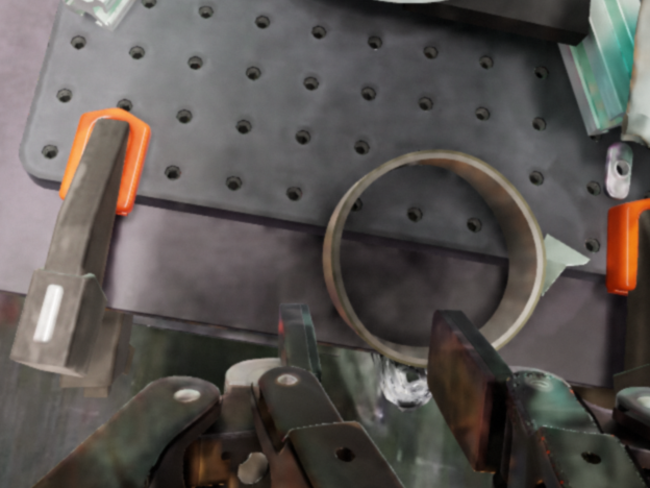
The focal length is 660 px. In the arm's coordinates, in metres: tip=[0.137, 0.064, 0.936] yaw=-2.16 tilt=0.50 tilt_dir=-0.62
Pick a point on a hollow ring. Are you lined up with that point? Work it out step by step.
Hollow ring: at (542, 255)
Where the gripper would land: (245, 386)
Gap right in the image ≈ 0.081 m
Gap up in the image ≈ 0.040 m
Image right, in the arm's axes = (cos(yaw), sin(yaw)) = (cos(-2.16), sin(-2.16)) = (-0.556, -0.831)
Image up, in the arm's axes = (-sin(yaw), cos(yaw)) = (0.831, -0.556)
Move = gap right * image right + gap up * image up = 0.081 * (-0.556, -0.831) + 0.040 * (0.831, -0.556) = (-0.012, -0.090) m
New position = tip + move = (0.137, 0.064) + (-0.012, -0.090) = (0.125, -0.026) m
Length of the move = sqrt((-0.012)^2 + (-0.090)^2) = 0.091 m
Lined up (within 0.02 m)? 0.091 >= 0.02, so no
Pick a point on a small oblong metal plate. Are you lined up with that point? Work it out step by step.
Small oblong metal plate: at (613, 190)
Where the gripper would land: (245, 386)
Gap right in the image ≈ 0.126 m
Gap up in the image ≈ 0.074 m
Image right, in the arm's axes = (cos(yaw), sin(yaw)) = (cos(-2.16), sin(-2.16)) = (-0.556, -0.831)
Image up, in the arm's axes = (-sin(yaw), cos(yaw)) = (0.831, -0.556)
Move = gap right * image right + gap up * image up = 0.126 * (-0.556, -0.831) + 0.074 * (0.831, -0.556) = (-0.009, -0.146) m
New position = tip + move = (0.137, 0.064) + (-0.009, -0.146) = (0.128, -0.082) m
Length of the move = sqrt((-0.009)^2 + (-0.146)^2) = 0.146 m
Lined up (within 0.02 m)? 0.146 >= 0.02, so no
